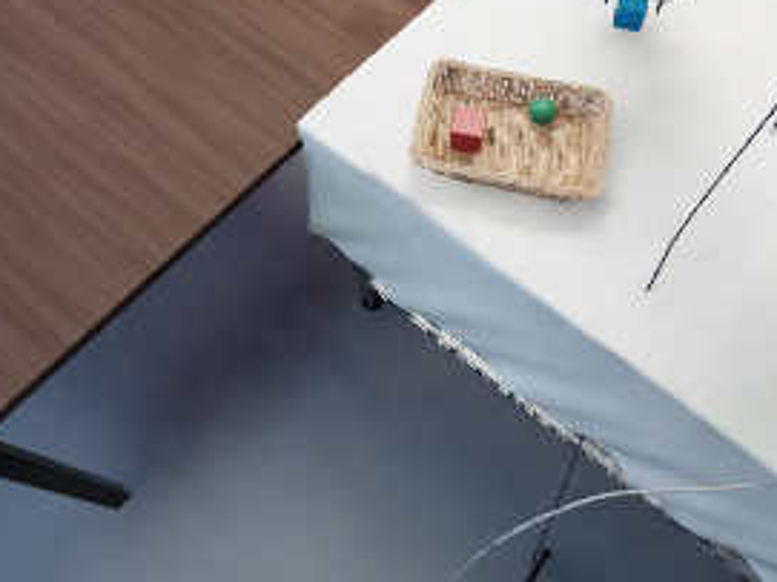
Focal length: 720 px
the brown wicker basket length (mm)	300
